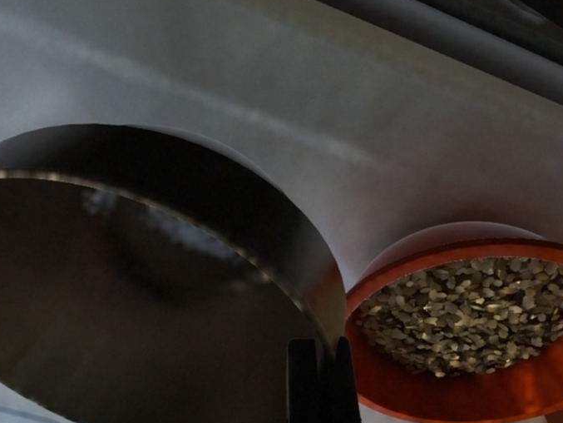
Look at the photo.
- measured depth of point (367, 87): 14.9 centimetres
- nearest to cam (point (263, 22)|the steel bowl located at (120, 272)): point (263, 22)
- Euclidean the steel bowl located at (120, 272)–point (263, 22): 10.9 centimetres
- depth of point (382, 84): 14.8 centimetres
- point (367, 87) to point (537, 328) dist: 12.7 centimetres
